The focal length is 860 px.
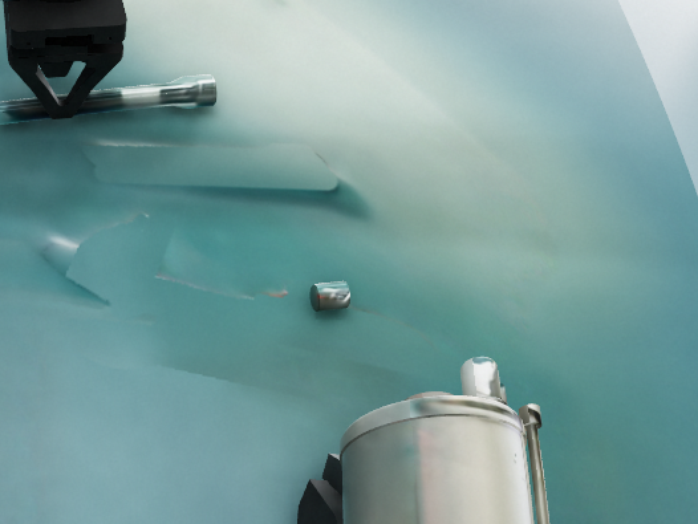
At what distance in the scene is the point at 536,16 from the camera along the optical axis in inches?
29.44

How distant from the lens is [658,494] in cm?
49.1

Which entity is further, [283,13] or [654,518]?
[283,13]

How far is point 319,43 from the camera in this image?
0.647m

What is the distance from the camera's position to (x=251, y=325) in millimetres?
485

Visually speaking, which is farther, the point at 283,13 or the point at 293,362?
the point at 283,13

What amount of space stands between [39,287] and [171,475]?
0.439 ft

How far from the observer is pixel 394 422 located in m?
0.325

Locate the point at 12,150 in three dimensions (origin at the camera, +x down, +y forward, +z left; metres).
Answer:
(-0.071, 0.513, 0.211)

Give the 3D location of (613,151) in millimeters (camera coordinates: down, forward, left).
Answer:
(-85, 662, -212)

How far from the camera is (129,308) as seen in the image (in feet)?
1.542

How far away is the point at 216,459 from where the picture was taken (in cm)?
43.2

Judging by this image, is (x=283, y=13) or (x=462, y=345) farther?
(x=283, y=13)

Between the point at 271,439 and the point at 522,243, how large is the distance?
0.230 m

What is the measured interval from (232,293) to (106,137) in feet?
0.462

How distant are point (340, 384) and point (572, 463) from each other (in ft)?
0.479

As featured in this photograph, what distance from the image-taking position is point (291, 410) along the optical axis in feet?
1.510
